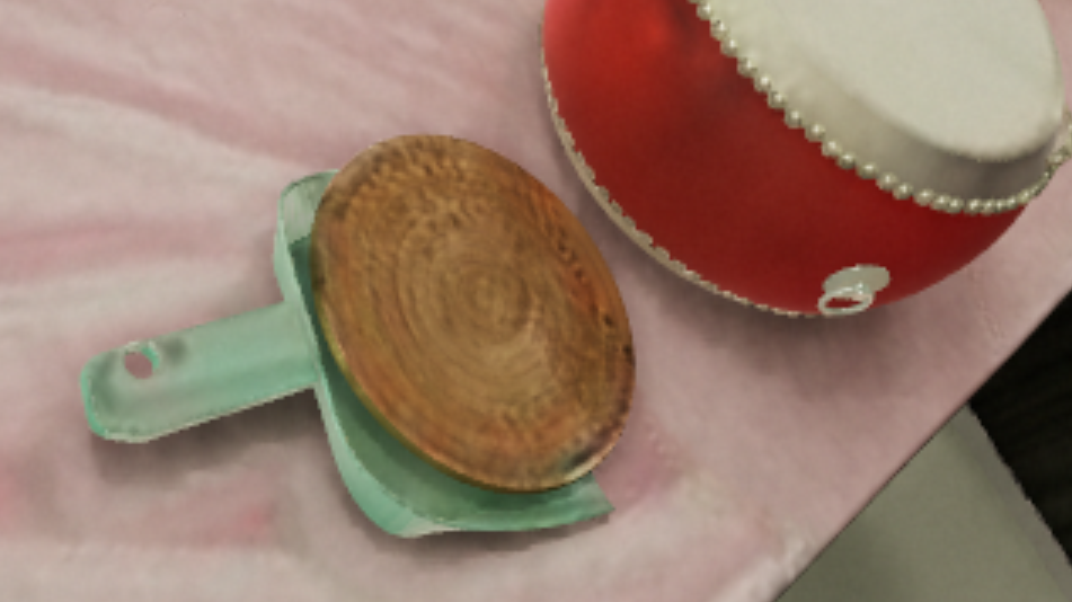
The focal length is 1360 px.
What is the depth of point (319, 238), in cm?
51.3
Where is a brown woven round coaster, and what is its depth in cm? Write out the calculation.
Position in the image: (475, 312)
Opposite edges: (333, 176), (610, 452)
Size in pixels = sqrt((610 - 333)^2 + (452 - 176)^2) = 391 px
True size: about 15.5 cm
Distance from the camera = focal length * true size / size in pixels = 1360 * 15.5 / 391 = 53.9 cm
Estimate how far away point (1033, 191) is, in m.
0.567
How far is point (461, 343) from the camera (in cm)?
52.5
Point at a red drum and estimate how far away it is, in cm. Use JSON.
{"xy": [789, 147], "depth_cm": 52.7}
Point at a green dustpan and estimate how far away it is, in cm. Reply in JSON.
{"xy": [174, 397], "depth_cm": 44.4}
